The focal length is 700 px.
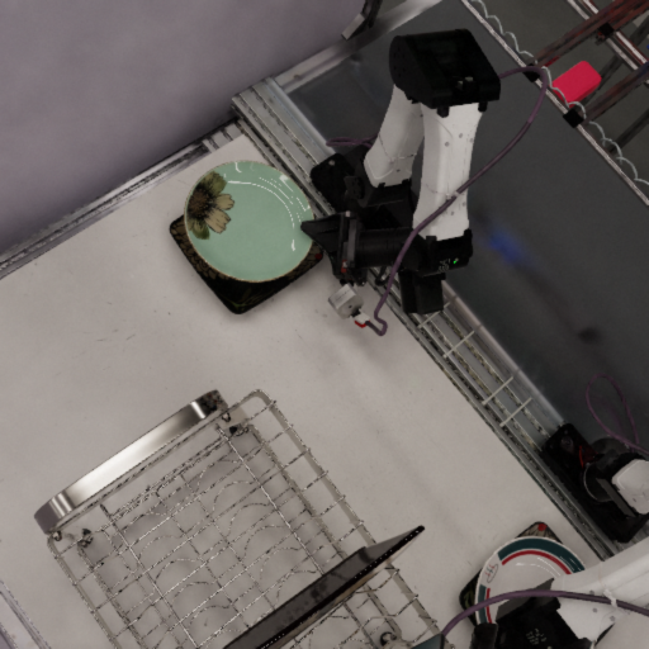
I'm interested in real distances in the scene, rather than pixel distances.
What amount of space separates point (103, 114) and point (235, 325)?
0.371m

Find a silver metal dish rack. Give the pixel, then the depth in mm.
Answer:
(209, 407), 668 mm

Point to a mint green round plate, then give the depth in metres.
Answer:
(249, 204), 1.110 metres

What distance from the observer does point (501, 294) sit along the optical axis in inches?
49.21

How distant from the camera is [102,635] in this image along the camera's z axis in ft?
3.158

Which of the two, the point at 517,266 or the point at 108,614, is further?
the point at 517,266

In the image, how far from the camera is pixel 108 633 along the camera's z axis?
638mm

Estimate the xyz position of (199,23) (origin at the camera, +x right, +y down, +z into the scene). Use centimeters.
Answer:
(-17.8, -43.0, 100.4)

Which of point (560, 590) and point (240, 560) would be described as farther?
point (240, 560)

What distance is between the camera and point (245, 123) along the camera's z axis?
126.7 cm

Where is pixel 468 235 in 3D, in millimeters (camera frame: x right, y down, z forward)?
(192, -119, 939)

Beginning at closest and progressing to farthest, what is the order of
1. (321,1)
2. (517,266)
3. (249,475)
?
(249,475)
(321,1)
(517,266)

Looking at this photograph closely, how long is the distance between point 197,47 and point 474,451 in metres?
0.766

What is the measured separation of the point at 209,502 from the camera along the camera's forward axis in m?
1.043

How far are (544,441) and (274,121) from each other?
73.2cm

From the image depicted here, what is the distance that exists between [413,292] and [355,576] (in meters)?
0.580

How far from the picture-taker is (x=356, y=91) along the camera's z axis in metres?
1.318

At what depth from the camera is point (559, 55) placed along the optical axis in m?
1.463

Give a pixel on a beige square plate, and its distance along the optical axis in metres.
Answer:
(312, 604), 0.512 metres

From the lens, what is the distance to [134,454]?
2.094ft
